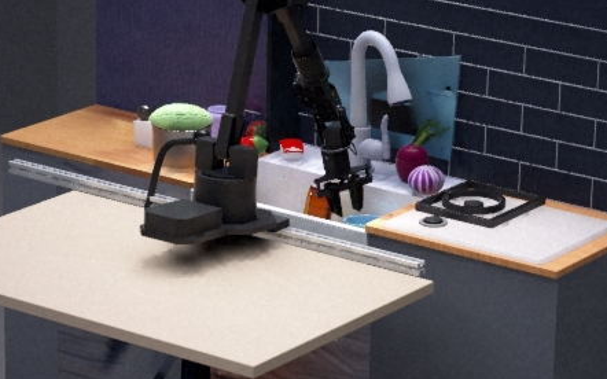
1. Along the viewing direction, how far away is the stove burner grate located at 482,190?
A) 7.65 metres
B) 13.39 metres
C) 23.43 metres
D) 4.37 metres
D
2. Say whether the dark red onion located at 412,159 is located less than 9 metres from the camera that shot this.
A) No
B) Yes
B
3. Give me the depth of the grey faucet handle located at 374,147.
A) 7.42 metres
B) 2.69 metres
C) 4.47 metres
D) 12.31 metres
C
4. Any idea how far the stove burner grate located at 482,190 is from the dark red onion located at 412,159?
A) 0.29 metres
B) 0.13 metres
B
